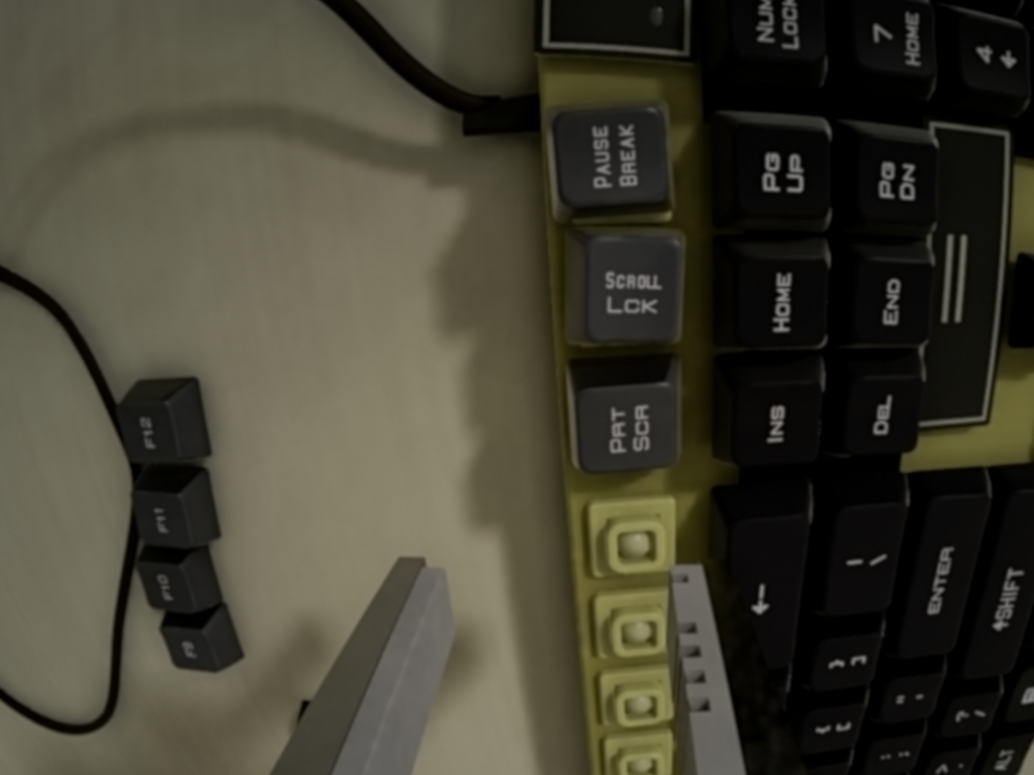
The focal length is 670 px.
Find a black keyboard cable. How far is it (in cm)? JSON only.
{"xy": [388, 57], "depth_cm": 8.5}
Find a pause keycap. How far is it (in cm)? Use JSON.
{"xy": [622, 144], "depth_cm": 8.3}
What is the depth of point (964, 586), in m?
0.120
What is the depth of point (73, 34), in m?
0.087
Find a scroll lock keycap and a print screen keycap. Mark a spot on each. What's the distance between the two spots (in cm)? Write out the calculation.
Scroll lock keycap: pixel (618, 280), depth ≈ 9.1 cm
Print screen keycap: pixel (611, 432), depth ≈ 10.0 cm
Offset in the image plane ≈ 2.1 cm
Depth offset = 10.0 − 9.1 = 0.9 cm
Straight-line distance = √(offset in the image plane² + depth offset²) = √(2.1² + 0.9²) = 2.3 cm
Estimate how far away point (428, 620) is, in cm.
7.4
